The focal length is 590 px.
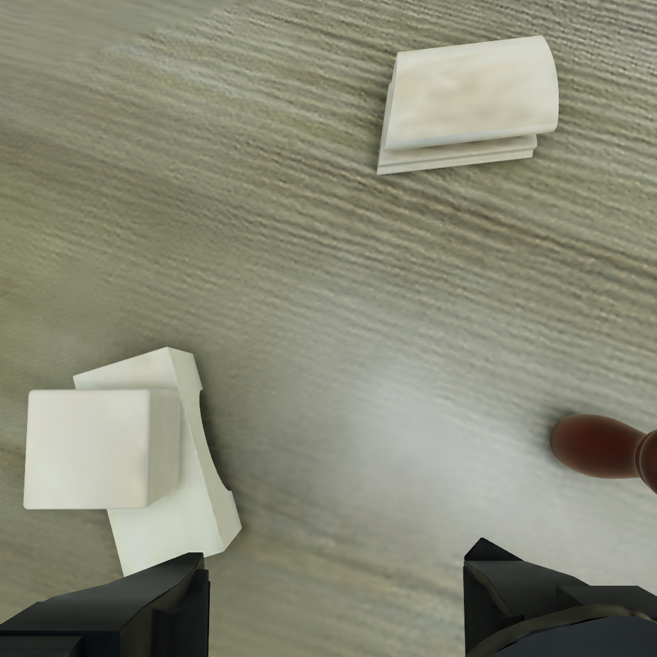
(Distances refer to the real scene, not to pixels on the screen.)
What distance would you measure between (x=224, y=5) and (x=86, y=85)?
2.28 inches

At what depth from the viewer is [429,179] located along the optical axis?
0.207 metres

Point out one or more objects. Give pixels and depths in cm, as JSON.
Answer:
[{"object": "light wooden block", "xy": [520, 85], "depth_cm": 17.9}, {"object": "light wooden cube", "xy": [72, 426], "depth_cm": 14.2}, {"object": "slim red wooden pin", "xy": [620, 452], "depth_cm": 15.2}]

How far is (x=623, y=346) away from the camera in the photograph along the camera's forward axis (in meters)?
0.199

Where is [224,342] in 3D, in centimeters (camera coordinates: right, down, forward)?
(-3.5, 0.5, 20.3)

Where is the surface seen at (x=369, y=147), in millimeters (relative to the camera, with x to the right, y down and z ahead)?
(15, -64, 209)

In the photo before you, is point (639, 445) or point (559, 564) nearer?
point (639, 445)

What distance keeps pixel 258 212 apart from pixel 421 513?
4.57 inches

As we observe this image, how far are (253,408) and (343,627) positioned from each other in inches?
3.02

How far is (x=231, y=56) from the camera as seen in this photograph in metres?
0.214

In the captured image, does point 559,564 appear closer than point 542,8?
Yes

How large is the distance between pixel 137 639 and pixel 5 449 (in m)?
0.158

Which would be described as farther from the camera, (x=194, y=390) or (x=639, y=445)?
(x=194, y=390)

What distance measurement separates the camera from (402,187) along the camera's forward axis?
0.680ft

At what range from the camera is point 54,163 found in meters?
0.211

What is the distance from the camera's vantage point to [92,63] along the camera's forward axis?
215 mm

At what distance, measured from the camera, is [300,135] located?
0.210 m

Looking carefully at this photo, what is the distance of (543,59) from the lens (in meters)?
0.180
